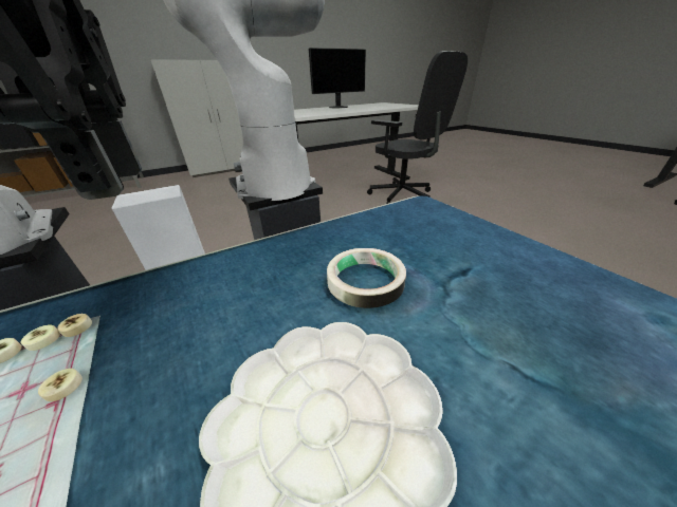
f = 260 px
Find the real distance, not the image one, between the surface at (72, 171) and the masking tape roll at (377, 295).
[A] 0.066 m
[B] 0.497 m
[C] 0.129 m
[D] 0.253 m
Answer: D
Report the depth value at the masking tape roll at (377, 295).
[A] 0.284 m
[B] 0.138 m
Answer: A
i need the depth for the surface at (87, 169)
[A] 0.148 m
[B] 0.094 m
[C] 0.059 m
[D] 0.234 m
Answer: A
